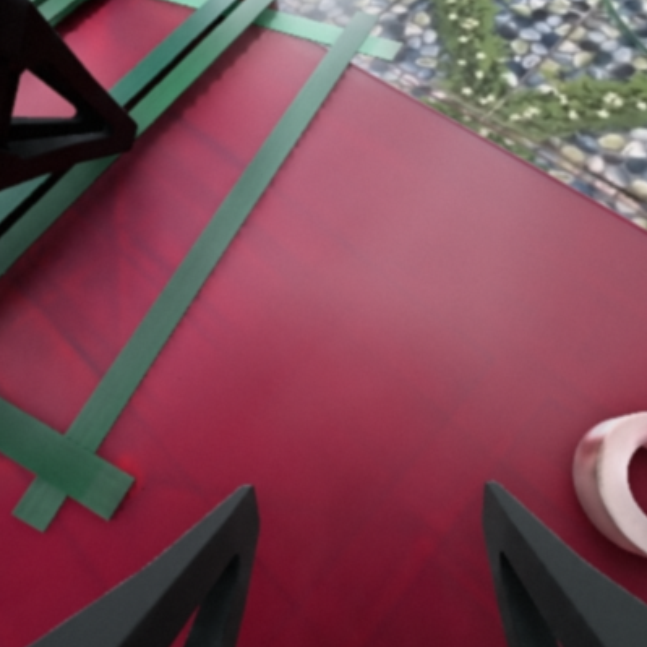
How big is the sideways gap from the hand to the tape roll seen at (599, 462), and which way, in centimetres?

Right 7.3 centimetres.

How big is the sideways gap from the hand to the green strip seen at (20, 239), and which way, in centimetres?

Left 16.0 centimetres.

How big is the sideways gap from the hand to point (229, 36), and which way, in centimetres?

Left 8.3 centimetres.

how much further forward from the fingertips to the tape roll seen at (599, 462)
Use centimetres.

2.6 centimetres.

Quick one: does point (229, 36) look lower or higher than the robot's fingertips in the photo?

Higher.

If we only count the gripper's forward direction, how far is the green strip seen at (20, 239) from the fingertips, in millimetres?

101 millimetres.

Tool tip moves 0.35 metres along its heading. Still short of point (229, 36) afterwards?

Nope.

